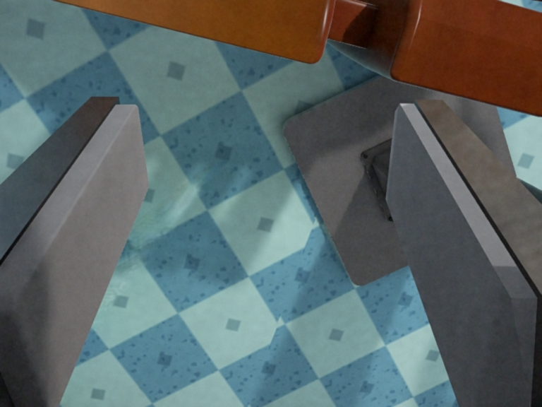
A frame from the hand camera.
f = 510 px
Report the depth value at pixel (295, 19). Tell me briefly. Answer: Depth: 0.14 m.
Report the depth value at pixel (89, 293). Tell me briefly. Answer: Depth: 0.05 m.
Report the depth value at pixel (333, 177). Tell me briefly. Answer: Depth: 1.22 m.
Report the depth value at pixel (339, 245). Tell me briefly. Answer: Depth: 1.29 m.
Report the depth value at pixel (330, 164). Tell me briefly. Answer: Depth: 1.21 m.
